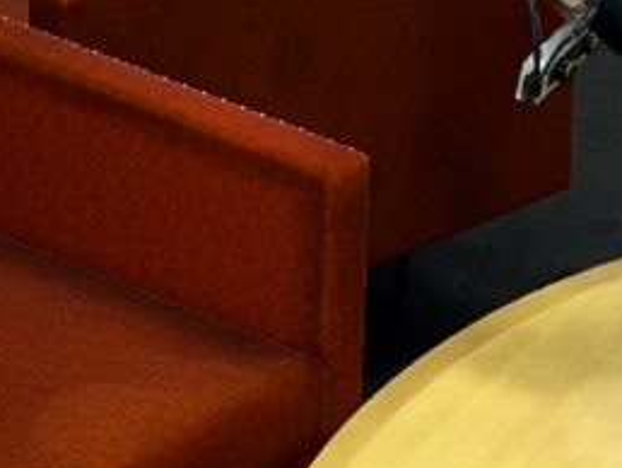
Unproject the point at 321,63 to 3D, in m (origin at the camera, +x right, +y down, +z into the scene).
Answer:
(0.012, -0.181, 5.132)

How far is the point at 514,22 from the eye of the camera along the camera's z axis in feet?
17.500

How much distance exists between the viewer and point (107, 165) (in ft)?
15.250

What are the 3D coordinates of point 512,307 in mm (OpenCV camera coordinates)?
(184, 67, 4405)

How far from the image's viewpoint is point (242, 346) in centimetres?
457.0

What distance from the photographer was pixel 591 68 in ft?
20.573

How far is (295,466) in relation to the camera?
4583 mm

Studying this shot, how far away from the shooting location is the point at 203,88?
5017 millimetres

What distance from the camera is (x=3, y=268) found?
4.691 meters

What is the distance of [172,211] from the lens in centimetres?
461.3

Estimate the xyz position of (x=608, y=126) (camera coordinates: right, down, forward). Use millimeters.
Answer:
(378, -136, 6106)

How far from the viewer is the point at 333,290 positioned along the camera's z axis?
4.535m
